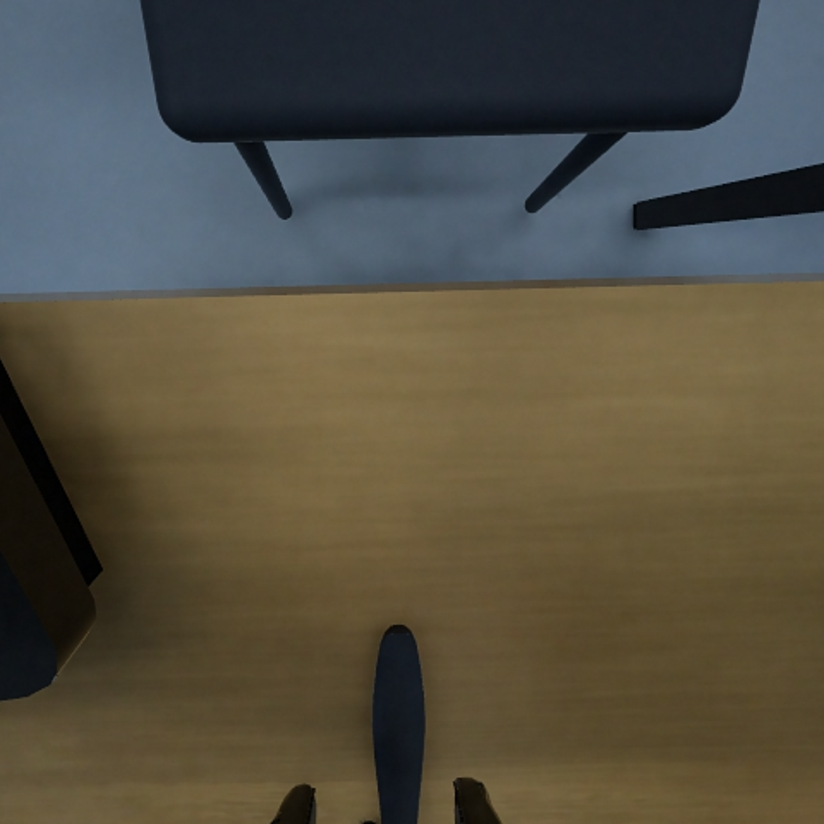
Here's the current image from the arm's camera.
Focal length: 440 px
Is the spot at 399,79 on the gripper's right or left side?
right
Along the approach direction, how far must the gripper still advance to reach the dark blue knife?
0.024 meters
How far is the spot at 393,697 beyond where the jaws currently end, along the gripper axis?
0.025 meters
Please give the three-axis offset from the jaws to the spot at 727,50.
right: 0.235 meters; up: 0.257 meters; forward: 0.281 meters
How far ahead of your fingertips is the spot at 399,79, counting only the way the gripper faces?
0.284 meters
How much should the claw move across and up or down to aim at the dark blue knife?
right: 0.002 meters; up: 0.005 meters
